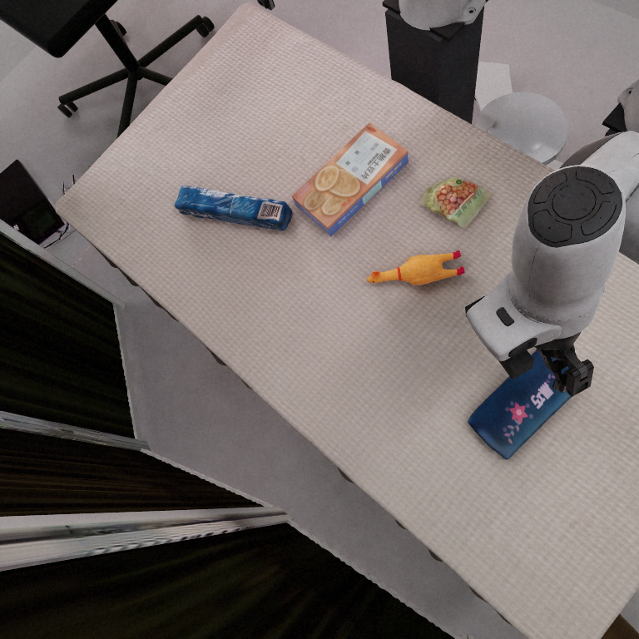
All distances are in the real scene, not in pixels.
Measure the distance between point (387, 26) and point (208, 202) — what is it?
546mm

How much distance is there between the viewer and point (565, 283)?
46.7 cm

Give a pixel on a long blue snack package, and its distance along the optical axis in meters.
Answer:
(236, 209), 0.984 meters

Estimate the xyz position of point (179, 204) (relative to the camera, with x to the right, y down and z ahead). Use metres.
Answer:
(-0.259, -0.213, 1.012)

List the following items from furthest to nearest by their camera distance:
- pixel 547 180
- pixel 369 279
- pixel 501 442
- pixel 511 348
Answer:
pixel 369 279 → pixel 501 442 → pixel 511 348 → pixel 547 180

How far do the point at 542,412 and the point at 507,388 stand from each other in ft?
0.191

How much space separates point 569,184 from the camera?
0.443m

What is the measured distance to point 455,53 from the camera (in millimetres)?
1143

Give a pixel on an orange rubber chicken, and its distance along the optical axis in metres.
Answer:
(409, 270), 0.892 metres

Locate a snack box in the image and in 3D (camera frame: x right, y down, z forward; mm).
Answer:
(352, 173), at (58, -258, 968)

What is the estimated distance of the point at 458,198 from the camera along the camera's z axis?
929 millimetres

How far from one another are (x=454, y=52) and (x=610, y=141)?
75.6 cm

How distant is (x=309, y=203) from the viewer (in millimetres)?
966

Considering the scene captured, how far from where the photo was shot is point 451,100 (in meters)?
1.270

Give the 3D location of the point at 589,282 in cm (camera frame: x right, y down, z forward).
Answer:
(23.0, -3.2, 46.8)

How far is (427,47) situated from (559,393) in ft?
2.406

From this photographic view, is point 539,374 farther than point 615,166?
Yes

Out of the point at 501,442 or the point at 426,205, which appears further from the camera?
the point at 426,205

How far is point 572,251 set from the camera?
17.12 inches

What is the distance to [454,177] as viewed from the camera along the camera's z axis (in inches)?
37.39

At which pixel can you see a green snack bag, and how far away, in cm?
(461, 196), 93.0 cm
